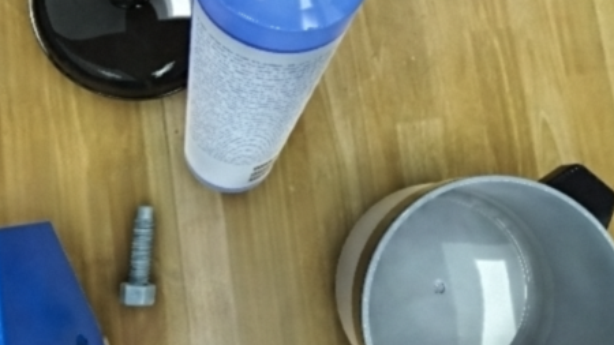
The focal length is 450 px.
Which sits further from the lens, the surface at (456,162) or the surface at (130,2)?
Answer:
the surface at (456,162)
Which sits further from the lens, the surface at (460,137) or the grey bolt located at (145,296)?
Answer:
the surface at (460,137)
Which sits further from the lens, the grey pot located at (430,278) or the blue bottle located at (285,25)?
Answer:
the grey pot
Give the depth of the surface at (594,273) relative to the camera. (in metres)
Answer:
approximately 0.244 m
Tell me the distance from the viewpoint to the surface at (276,296). (in metres)
Answer:
approximately 0.257 m
I want to know how far the surface at (545,277) is from the camera. (in metres)
Answer:
approximately 0.276 m
At what distance from the camera does the surface at (560,149) appear in metres?
Answer:
approximately 0.295 m
